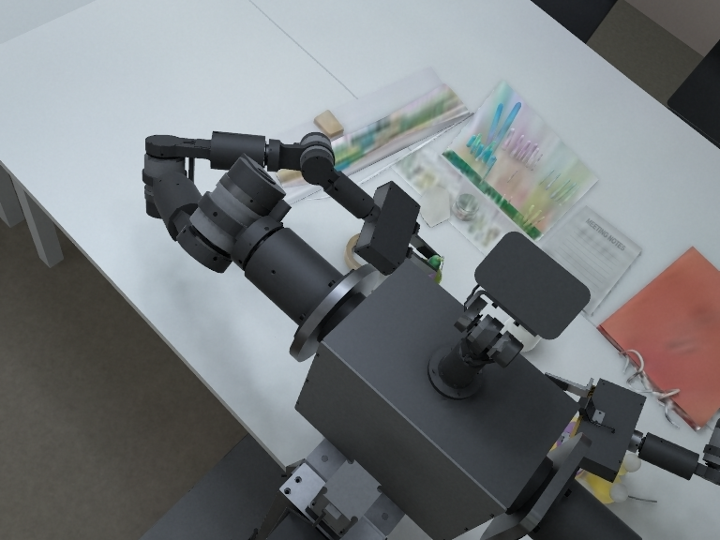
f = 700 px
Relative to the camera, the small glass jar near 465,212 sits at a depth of 5 ft.
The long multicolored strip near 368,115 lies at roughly 6 ft from the camera.
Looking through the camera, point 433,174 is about 5 ft away.
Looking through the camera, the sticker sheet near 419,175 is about 5 ft away.
